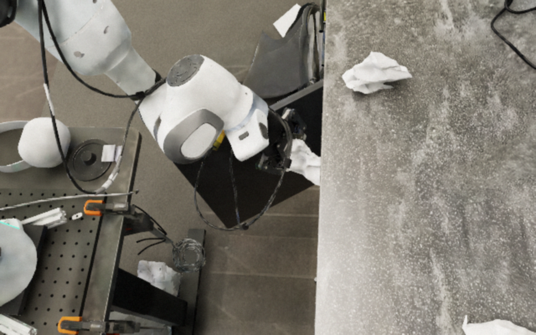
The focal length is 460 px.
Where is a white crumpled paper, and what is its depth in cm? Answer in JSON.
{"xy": [370, 74], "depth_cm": 88.4}
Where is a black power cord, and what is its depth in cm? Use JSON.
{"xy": [528, 10], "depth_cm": 94.7}
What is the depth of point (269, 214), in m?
1.77
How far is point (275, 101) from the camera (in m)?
1.97
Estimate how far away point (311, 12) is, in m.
1.89
